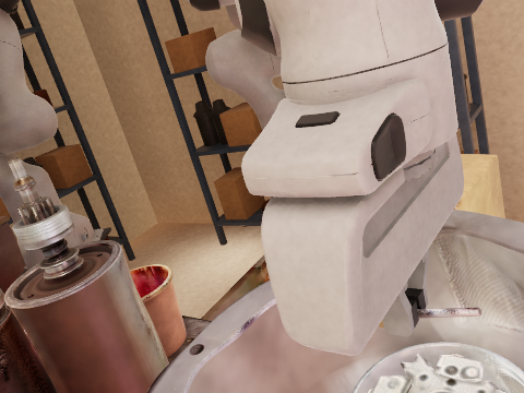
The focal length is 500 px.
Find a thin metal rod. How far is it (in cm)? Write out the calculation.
Pixel: (477, 312)
Edge pixels: (417, 313), (481, 311)
Apparent size = √((481 − 417)² + (313 − 311)²) = 64 px
Physical size ≈ 3.8 cm
Depth = focal length × physical size / apparent size = 500 × 3.8 / 64 = 29.7 cm
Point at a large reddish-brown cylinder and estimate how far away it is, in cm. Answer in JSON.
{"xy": [111, 346], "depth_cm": 53.2}
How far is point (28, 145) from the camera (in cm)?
106.8
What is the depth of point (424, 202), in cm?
29.6
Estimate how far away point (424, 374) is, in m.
0.347
